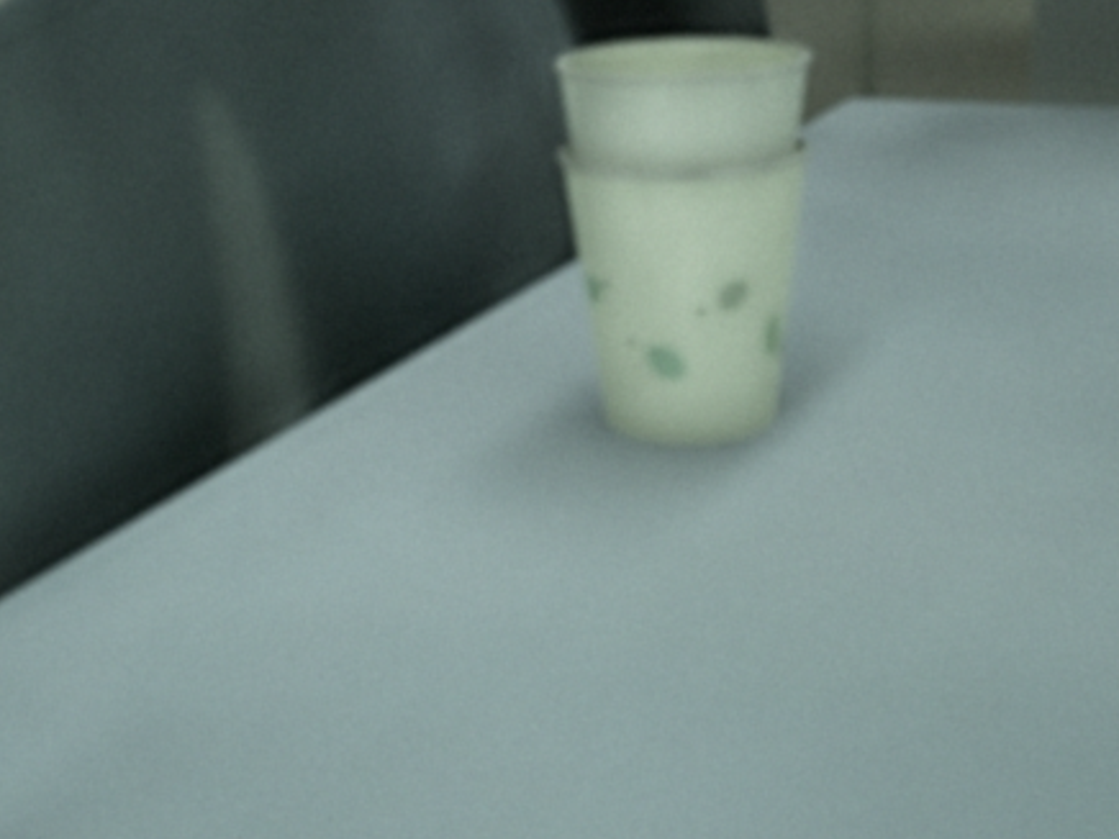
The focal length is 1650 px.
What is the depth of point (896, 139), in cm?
89.0
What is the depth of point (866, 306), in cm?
60.5
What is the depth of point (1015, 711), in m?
0.336
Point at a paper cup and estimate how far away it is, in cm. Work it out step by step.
Position in the image: (686, 260)
Opposite edges: (585, 293), (790, 289)
Size in the image = sqrt((790 - 585)**2 + (293 - 289)**2) = 205 px
True size ~ 6.0 cm
Distance from the camera = focal length * true size / size in the image = 1650 * 6.0 / 205 = 48.3 cm
